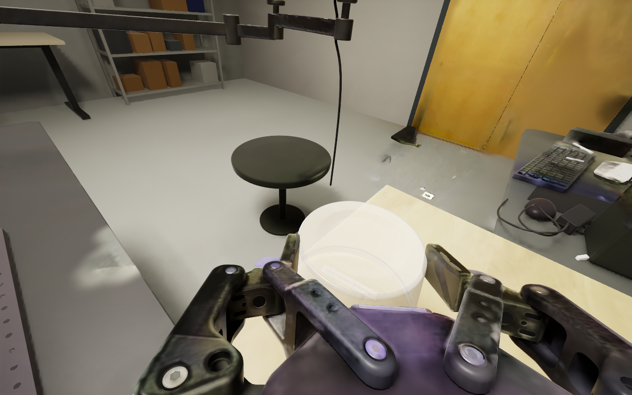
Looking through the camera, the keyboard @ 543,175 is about 80.7cm away.
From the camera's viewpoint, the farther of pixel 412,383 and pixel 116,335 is pixel 116,335.
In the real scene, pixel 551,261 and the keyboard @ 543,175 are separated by 72.8cm, point to point.
